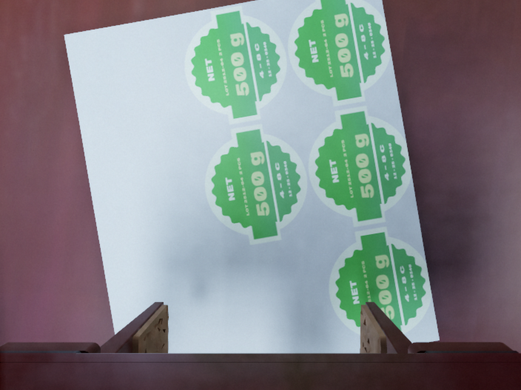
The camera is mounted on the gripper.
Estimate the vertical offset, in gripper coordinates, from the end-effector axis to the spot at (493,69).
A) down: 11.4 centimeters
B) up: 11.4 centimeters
B
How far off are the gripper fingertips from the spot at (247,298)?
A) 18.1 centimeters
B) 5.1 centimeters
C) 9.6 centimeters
B
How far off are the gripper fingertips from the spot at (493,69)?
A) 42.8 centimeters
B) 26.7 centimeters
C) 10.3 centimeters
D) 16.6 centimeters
D
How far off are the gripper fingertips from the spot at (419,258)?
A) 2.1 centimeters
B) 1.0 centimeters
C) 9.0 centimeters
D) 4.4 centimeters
C
